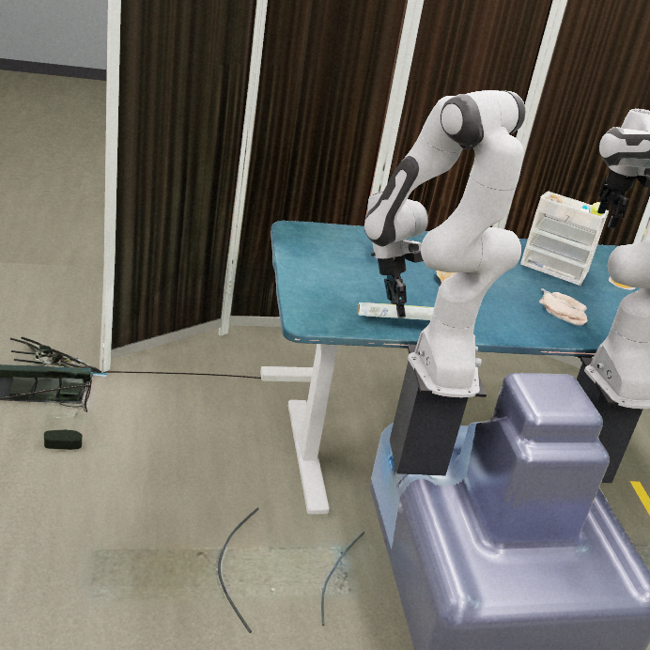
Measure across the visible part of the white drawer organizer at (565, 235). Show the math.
Actual size ≈ 25.8 cm
Opposite edges: (551, 275), (576, 200)
Size in the image = sqrt((576 - 551)^2 + (275 - 200)^2) = 79 px
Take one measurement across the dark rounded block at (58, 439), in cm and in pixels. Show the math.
Actual size ≈ 11.7 cm
Opposite edges: (44, 439), (82, 439)
Size in the image = 82 - 44 = 38 px
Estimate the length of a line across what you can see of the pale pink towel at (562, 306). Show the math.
Actual size ≈ 14.7 cm
Opposite edges: (542, 297), (587, 317)
Size in the image = sqrt((587 - 542)^2 + (317 - 297)^2) = 49 px
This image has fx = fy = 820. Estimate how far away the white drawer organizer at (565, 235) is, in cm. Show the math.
Distance = focal length * actual size / size in the image = 820 * 25.8 / 79 = 267.8 cm
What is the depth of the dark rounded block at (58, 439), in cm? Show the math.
Distance = focal length * actual size / size in the image = 820 * 11.7 / 38 = 252.5 cm
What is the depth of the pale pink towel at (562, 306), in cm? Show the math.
Distance = focal length * actual size / size in the image = 820 * 14.7 / 49 = 246.0 cm
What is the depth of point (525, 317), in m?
2.454
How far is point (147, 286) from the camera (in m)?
3.044
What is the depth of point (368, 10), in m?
2.877
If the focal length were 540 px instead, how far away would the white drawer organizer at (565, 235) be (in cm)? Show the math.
Distance = focal length * actual size / size in the image = 540 * 25.8 / 79 = 176.4 cm
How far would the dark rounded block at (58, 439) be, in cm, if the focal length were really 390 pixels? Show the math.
Distance = focal length * actual size / size in the image = 390 * 11.7 / 38 = 120.1 cm
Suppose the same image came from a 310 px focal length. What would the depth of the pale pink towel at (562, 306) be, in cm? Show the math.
Distance = focal length * actual size / size in the image = 310 * 14.7 / 49 = 93.0 cm
